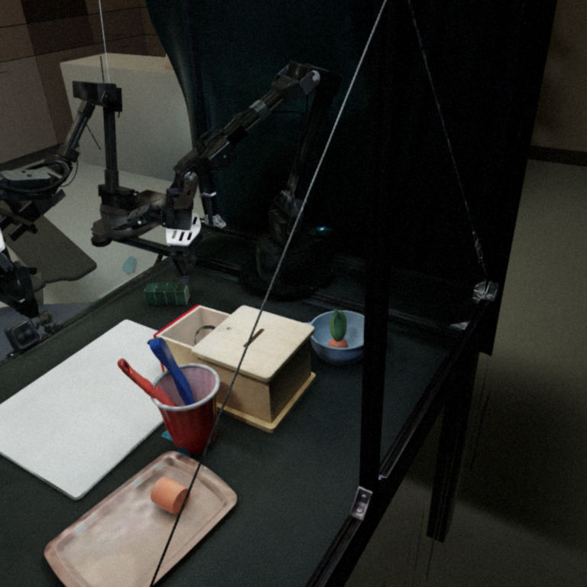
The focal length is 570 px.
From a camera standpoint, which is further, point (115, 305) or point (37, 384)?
point (115, 305)

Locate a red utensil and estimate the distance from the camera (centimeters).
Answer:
[140,380], 78.4 centimeters

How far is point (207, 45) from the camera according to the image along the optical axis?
1.289 metres

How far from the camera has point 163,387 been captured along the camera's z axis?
855 millimetres

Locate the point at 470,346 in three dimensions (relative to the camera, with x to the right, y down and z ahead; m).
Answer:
(0.334, 0.100, 1.067)

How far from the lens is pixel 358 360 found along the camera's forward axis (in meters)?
1.028

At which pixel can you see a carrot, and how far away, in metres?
(338, 319), 1.017 metres

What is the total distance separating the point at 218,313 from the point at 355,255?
0.478 m

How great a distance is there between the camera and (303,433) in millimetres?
892

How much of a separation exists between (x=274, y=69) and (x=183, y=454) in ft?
2.787

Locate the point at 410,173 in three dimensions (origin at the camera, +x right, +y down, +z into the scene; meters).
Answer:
(0.241, -0.249, 1.168)

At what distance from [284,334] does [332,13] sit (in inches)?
25.71

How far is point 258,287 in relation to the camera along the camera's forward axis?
4.035 feet

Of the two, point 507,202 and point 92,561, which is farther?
point 507,202

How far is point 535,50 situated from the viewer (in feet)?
3.120

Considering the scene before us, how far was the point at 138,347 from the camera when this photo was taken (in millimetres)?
1093

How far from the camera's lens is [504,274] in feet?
3.839

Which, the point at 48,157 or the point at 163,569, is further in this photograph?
the point at 48,157

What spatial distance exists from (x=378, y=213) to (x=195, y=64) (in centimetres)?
94.7
